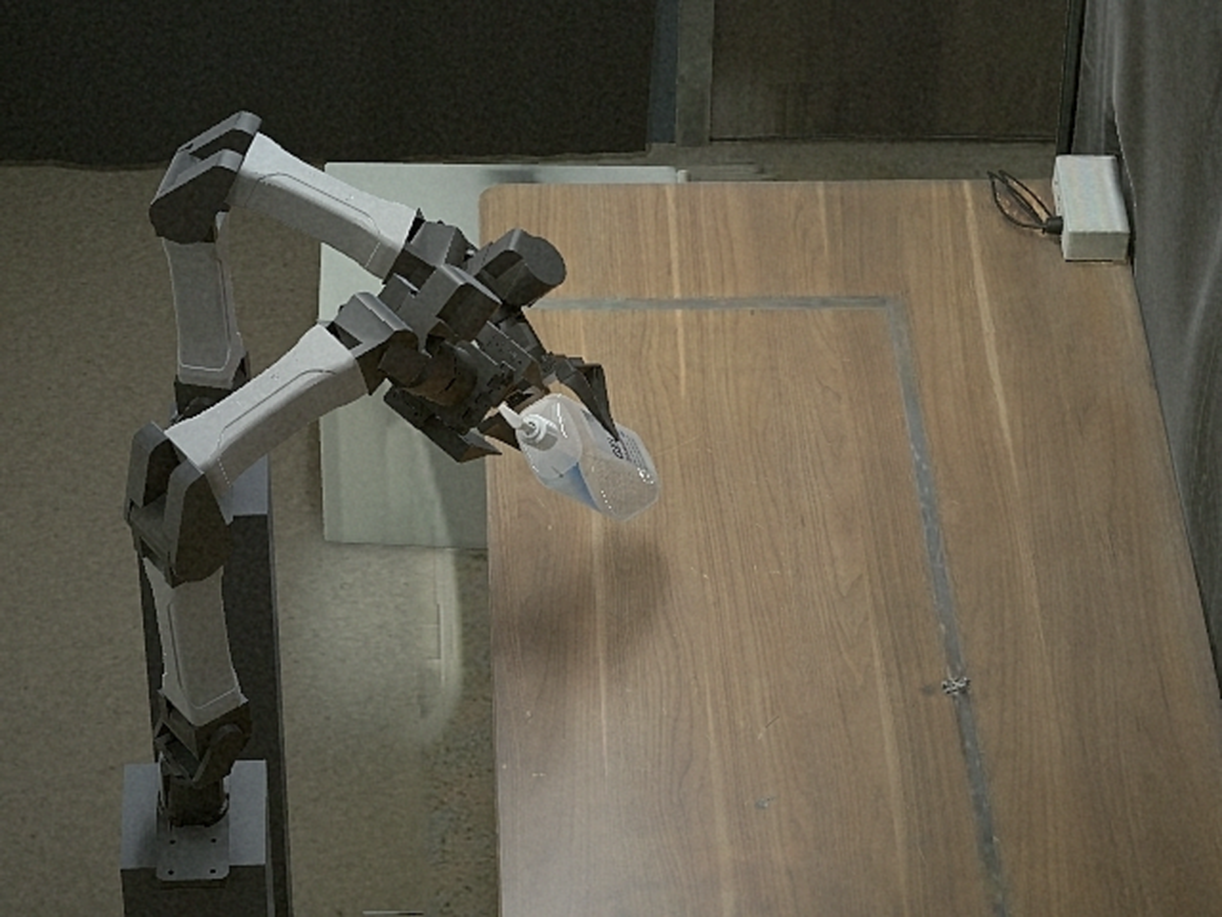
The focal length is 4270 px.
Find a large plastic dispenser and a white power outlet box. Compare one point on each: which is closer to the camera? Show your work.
Large plastic dispenser: pixel (615, 486), depth ≈ 431.3 cm
White power outlet box: pixel (1091, 214), depth ≈ 483.4 cm
Comparison: 431.3 < 483.4
Answer: large plastic dispenser
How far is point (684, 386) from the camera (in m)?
4.675
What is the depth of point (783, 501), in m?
4.540
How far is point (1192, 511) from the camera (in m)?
4.471
